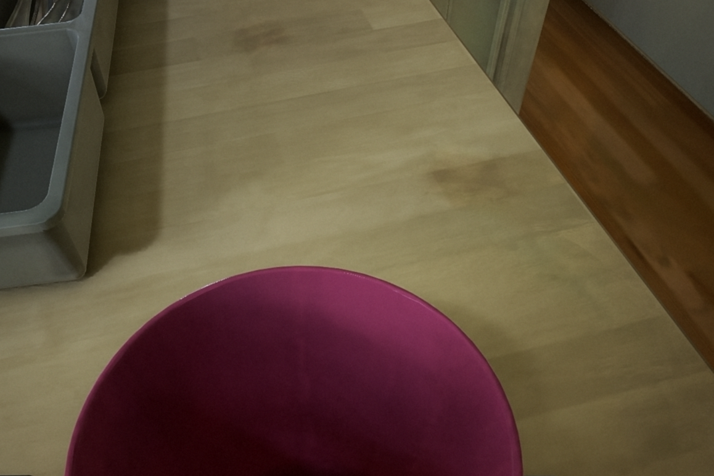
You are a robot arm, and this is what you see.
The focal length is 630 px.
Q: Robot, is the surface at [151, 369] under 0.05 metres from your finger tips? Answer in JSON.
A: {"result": true}
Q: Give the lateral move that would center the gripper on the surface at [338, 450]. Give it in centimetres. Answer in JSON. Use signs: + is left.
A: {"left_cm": -1.3}
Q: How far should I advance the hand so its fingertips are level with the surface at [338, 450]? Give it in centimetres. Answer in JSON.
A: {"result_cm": 4.0}
